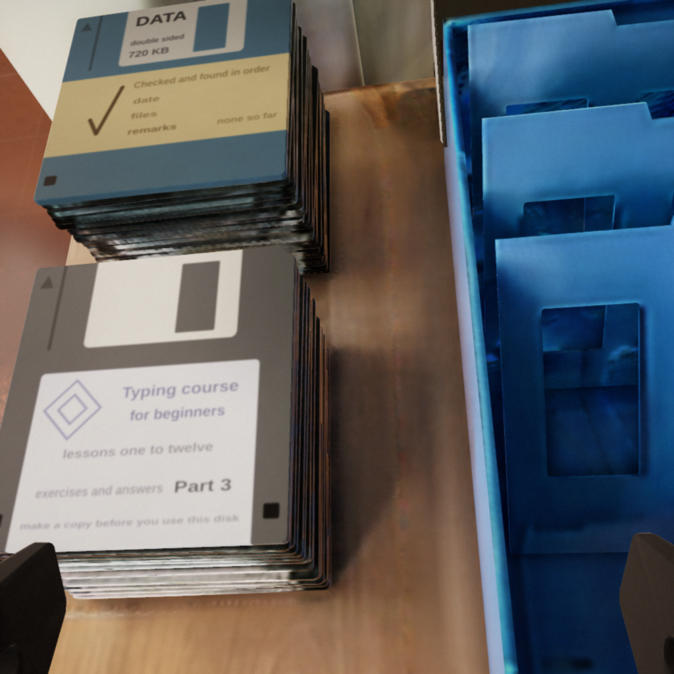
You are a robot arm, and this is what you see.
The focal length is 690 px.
Q: The spot at pixel (259, 154) is how far from the camera?
A: Around 23.9 cm.
Q: Which is farther away in this picture, the spot at pixel (197, 178) or the spot at pixel (112, 545)?
A: The spot at pixel (197, 178).
Q: what is distance of the spot at pixel (180, 130) to the camera
A: Around 25.0 cm.
Q: Find the depth of the spot at pixel (524, 11).
A: Around 24.8 cm.
Q: depth from camera for the spot at pixel (569, 29)
A: Around 23.2 cm.
Q: Straight-line distance, the spot at pixel (569, 29) to the spot at pixel (112, 545)?
A: Around 21.9 cm.
